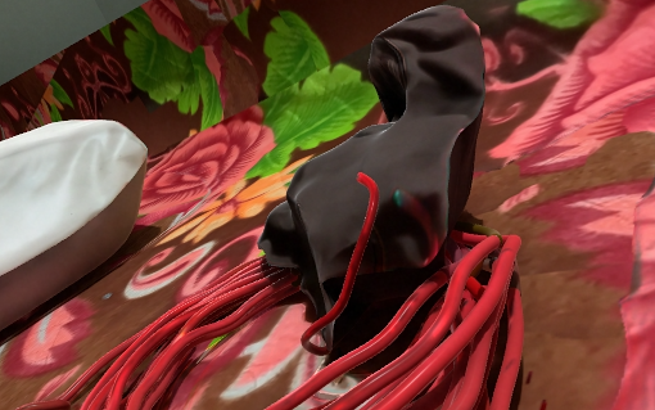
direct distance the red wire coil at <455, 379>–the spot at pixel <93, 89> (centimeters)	99
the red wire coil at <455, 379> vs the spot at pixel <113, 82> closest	red wire coil at <455, 379>
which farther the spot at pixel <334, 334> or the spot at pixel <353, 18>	spot at pixel <353, 18>
